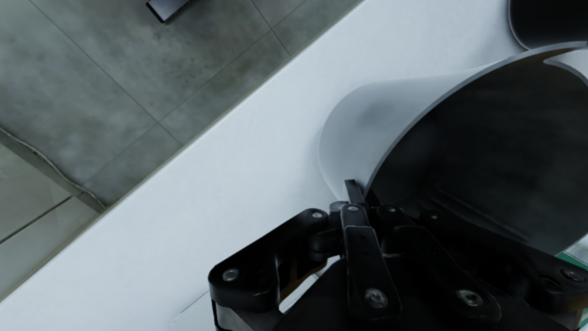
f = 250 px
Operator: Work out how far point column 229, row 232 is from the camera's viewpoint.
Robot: approximately 32.7 centimeters
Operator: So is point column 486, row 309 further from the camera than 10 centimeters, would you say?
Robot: no
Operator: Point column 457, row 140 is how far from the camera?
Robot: approximately 25.7 centimeters
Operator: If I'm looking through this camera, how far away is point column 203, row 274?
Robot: approximately 33.9 centimeters
